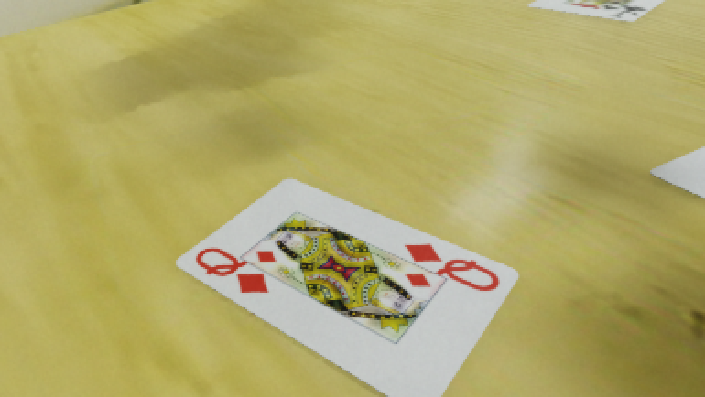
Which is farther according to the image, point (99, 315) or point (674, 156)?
point (674, 156)

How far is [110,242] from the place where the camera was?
0.179m

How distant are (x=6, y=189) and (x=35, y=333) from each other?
0.291 ft

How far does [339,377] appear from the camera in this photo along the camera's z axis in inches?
5.69

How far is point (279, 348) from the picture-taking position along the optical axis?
0.150 m

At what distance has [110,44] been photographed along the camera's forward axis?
34.3 centimetres

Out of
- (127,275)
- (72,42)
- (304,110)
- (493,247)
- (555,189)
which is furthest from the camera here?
(72,42)

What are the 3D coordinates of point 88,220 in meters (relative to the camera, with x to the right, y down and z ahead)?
(-0.100, 0.009, 0.188)

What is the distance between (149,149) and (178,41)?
0.147 meters

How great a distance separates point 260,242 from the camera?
18.3cm

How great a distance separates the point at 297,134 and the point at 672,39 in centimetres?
23.1

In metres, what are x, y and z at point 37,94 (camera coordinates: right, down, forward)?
(-0.181, -0.060, 0.277)

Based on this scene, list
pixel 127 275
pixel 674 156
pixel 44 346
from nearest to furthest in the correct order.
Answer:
pixel 44 346 → pixel 127 275 → pixel 674 156

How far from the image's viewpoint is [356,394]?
14.1 cm

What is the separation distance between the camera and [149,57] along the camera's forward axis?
0.324 metres

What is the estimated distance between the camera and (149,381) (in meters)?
0.137

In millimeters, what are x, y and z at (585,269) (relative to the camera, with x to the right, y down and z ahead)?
(67, 21, 186)

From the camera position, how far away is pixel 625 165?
0.236 m

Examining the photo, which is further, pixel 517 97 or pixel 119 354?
pixel 517 97

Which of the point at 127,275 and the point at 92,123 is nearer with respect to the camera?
the point at 127,275

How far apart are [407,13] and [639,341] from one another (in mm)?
286

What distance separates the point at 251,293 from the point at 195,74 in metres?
0.184

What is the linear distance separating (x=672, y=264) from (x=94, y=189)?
20.0cm
